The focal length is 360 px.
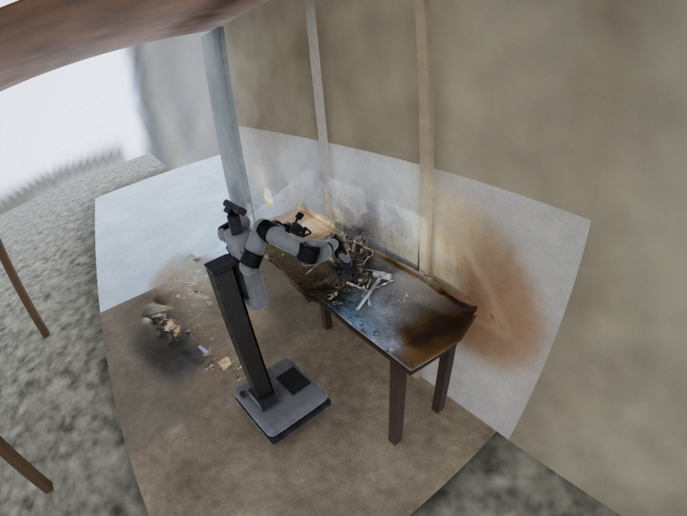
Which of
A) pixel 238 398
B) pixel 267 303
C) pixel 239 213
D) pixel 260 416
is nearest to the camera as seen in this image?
pixel 239 213

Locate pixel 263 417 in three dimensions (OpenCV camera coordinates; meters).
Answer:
(-0.491, 0.976, 2.001)

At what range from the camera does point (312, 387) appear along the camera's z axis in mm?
2192

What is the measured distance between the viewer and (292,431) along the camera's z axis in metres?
2.04

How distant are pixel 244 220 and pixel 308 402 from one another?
3.852ft

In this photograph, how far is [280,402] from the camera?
2.10 meters

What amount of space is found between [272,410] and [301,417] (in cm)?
18.4

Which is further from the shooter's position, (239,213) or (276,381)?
(276,381)

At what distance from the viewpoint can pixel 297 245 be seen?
139.4 cm

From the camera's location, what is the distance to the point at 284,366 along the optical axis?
236.2 centimetres

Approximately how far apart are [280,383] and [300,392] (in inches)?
6.35

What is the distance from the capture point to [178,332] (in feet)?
9.73

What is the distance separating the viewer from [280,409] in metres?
2.05

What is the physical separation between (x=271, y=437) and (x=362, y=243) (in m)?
1.34

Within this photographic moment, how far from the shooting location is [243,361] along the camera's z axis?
1838mm

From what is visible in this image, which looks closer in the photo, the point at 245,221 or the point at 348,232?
the point at 245,221

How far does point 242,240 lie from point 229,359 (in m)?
1.54

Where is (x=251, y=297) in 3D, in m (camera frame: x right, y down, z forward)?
(-0.447, 0.192, 1.696)

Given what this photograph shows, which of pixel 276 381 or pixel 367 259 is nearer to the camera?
pixel 367 259

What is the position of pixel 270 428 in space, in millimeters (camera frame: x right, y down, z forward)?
(-434, 1018, 1933)

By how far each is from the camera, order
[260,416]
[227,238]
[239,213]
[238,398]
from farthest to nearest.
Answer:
[238,398] > [260,416] > [227,238] > [239,213]

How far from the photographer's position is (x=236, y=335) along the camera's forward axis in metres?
1.74

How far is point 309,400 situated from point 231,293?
2.999ft
